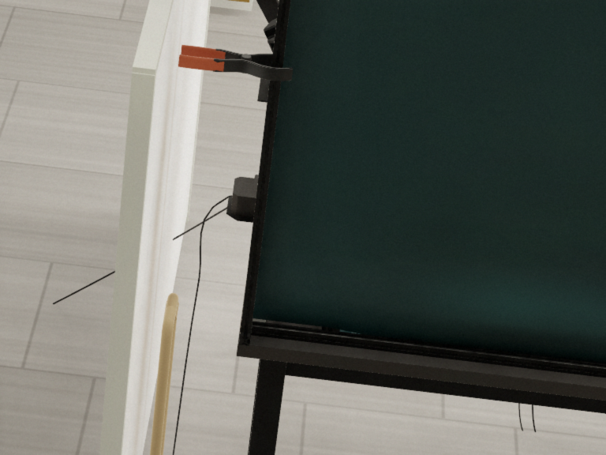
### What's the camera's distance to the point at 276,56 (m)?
~4.05 m

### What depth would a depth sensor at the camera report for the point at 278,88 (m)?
~4.08 m

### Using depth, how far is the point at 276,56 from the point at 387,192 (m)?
~0.34 m

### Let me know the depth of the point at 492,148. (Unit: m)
~4.14 m

